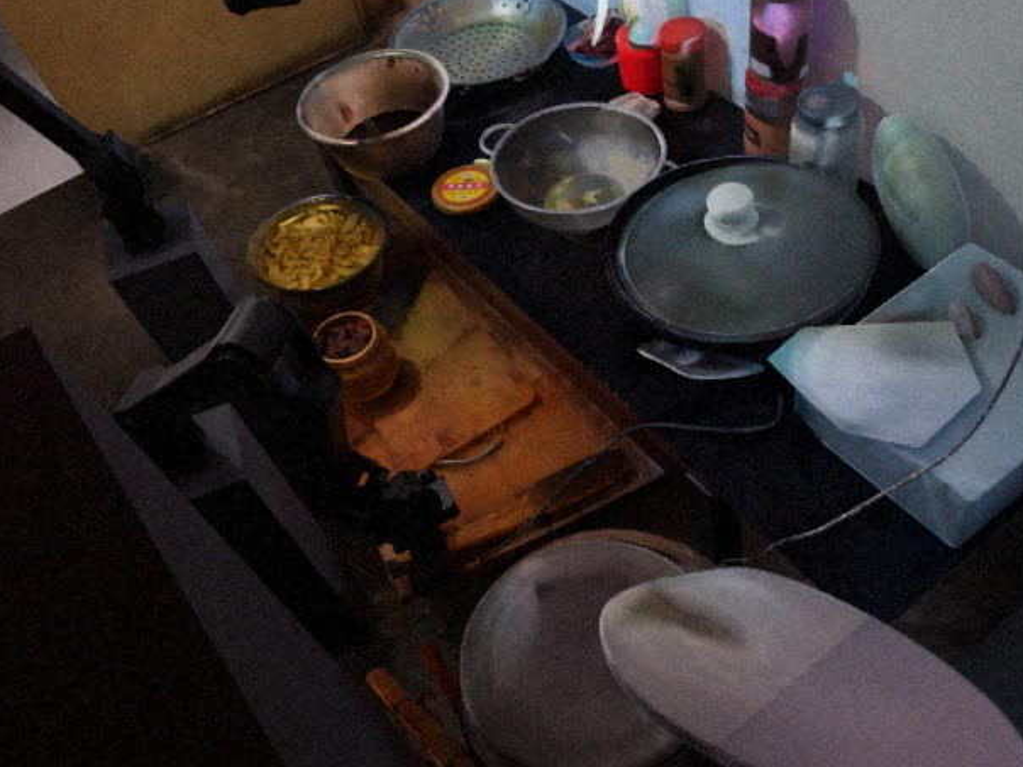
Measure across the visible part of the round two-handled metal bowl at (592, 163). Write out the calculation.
Actual span ≈ 24.7 cm
Endpoints: (499, 193), (665, 140)
Span in pixels = √((665 - 499)² + (193 - 140)²) = 174 px
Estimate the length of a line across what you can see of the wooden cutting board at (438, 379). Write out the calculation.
Actual span ≈ 24.8 cm
Endpoints: (377, 430), (489, 337)
Span in pixels = √((489 - 377)² + (430 - 337)²) = 146 px
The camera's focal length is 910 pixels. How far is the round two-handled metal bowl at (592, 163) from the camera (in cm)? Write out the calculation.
Depth = focal length · actual span / span in pixels = 910 · 24.7 / 174 = 129.2 cm
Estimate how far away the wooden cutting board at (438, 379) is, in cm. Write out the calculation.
Depth = focal length · actual span / span in pixels = 910 · 24.8 / 146 = 154.6 cm
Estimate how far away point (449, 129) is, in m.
1.51
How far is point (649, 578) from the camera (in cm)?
100.6
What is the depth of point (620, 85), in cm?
151.9
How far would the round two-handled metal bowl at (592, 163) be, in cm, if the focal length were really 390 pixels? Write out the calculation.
Depth = focal length · actual span / span in pixels = 390 · 24.7 / 174 = 55.4 cm
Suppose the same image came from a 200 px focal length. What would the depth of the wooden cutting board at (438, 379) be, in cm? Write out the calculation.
Depth = focal length · actual span / span in pixels = 200 · 24.8 / 146 = 34.0 cm
